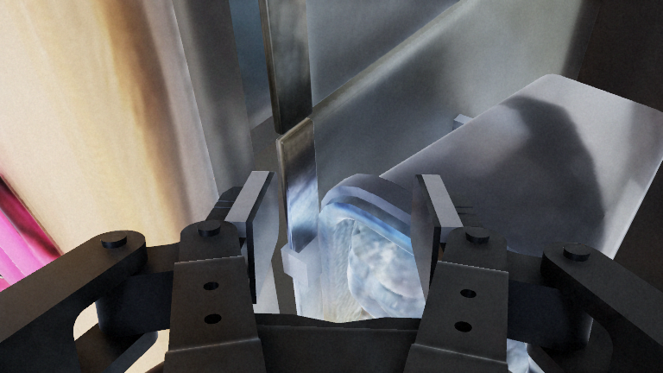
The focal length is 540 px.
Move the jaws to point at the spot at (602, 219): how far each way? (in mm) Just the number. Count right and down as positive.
[+120, +45]
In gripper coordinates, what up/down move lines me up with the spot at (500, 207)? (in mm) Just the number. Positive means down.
+38
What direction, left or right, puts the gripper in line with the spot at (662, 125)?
right
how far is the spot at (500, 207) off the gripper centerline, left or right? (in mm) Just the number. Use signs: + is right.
+71
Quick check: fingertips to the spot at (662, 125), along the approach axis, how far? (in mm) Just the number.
175
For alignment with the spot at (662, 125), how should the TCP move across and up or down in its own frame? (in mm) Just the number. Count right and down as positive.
[+185, +20]
